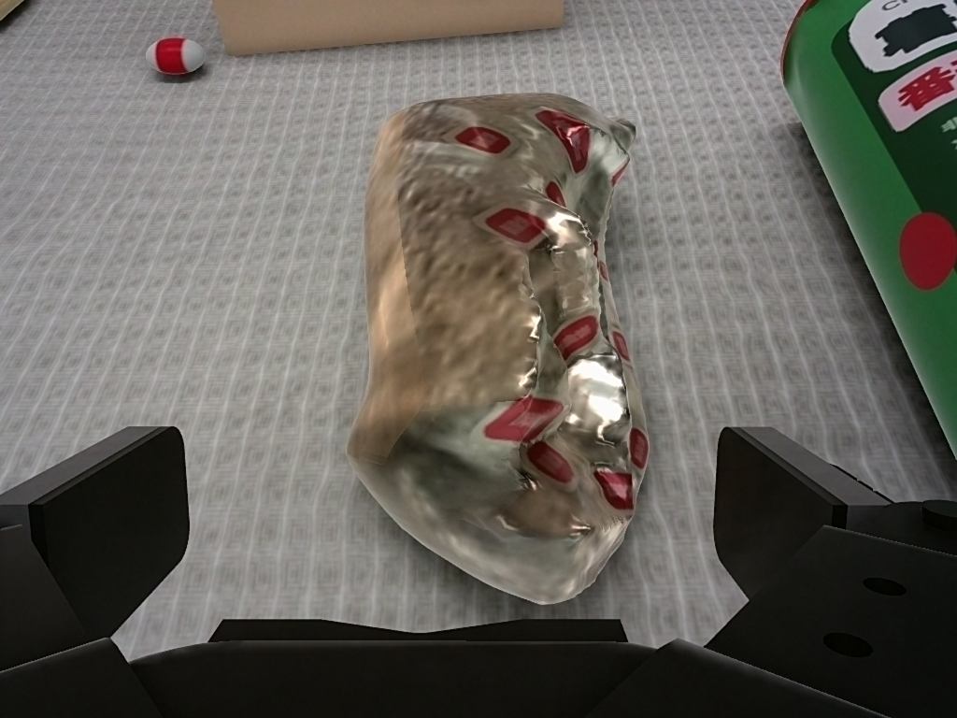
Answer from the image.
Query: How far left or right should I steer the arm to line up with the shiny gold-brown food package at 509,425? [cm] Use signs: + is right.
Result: +1.0
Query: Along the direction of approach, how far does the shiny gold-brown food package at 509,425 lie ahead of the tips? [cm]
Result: 1.1
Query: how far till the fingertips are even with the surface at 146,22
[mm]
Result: 261
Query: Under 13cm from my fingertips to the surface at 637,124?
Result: nope
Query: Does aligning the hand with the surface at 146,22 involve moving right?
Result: nope
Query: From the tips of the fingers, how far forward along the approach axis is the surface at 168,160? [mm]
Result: 176
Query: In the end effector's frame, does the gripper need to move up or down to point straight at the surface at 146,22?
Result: up
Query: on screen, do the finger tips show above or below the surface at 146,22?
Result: below
